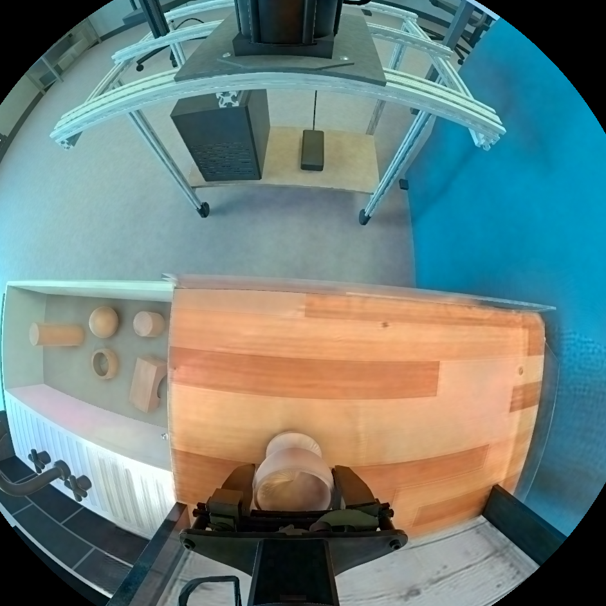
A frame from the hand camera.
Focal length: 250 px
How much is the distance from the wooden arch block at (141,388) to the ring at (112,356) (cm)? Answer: approximately 7.6 cm
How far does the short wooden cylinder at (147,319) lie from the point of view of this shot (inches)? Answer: approximately 9.3 in
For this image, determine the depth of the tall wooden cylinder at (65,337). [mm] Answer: approximately 216 mm
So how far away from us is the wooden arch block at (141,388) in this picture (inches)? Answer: approximately 8.9 in
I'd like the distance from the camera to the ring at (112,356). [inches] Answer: approximately 9.8 in
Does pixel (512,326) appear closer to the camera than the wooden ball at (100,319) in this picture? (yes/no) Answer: yes
